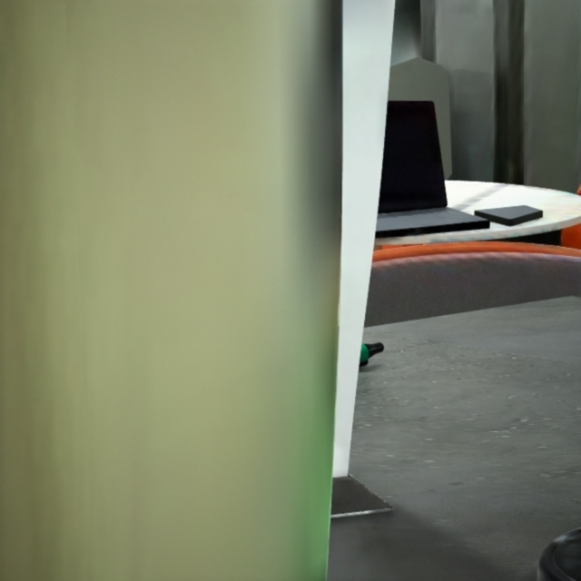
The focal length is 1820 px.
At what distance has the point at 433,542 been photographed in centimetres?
80.2

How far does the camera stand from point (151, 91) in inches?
16.93

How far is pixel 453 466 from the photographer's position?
36.40 inches

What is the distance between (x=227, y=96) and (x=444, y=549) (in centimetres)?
39.2

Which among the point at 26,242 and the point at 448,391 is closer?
the point at 26,242

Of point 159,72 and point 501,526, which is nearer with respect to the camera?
point 159,72

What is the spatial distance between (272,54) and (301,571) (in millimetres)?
138

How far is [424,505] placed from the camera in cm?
85.8

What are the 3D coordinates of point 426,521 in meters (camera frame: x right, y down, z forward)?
(0.062, 0.106, 0.833)

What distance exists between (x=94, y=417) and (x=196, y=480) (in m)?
0.035

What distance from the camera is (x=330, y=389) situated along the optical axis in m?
0.482

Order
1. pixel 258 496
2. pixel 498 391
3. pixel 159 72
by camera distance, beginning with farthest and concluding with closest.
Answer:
pixel 498 391 → pixel 258 496 → pixel 159 72

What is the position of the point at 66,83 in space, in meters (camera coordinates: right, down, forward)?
(-0.052, -0.048, 0.421)

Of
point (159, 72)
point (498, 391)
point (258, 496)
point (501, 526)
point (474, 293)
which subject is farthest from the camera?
point (474, 293)

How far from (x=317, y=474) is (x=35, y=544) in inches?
3.06

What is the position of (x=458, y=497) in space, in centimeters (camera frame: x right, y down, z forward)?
(8.1, 9.9, 86.9)

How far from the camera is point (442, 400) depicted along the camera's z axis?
106.5 centimetres

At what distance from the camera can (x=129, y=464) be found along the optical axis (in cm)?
44.4

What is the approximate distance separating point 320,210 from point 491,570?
0.336 meters

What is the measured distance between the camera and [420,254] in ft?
8.140

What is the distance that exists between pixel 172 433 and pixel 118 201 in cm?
6.1

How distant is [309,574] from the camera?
0.486 m
